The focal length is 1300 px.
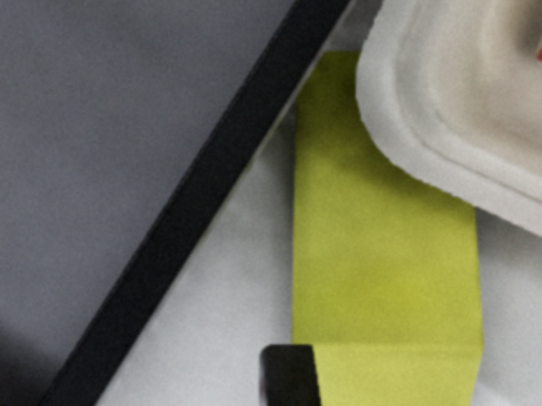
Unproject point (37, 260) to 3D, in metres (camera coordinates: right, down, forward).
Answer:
(-0.041, 0.010, 0.228)

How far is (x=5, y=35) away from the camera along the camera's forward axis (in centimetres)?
23.6

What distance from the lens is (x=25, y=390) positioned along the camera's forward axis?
0.736 feet

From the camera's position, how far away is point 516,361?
0.738 feet

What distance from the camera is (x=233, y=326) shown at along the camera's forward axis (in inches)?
8.96

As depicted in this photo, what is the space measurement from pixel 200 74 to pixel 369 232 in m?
0.045

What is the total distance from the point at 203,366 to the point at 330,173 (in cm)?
4.1

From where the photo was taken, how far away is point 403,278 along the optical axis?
207mm

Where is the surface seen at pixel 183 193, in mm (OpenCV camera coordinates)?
(-12, -1, 178)

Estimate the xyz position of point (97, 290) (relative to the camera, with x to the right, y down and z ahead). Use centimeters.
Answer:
(-3.0, 1.5, 22.7)

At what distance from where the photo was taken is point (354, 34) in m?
0.236

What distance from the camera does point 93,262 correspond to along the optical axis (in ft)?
0.748

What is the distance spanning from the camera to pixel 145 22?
235 millimetres

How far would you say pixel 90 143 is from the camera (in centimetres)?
23.2
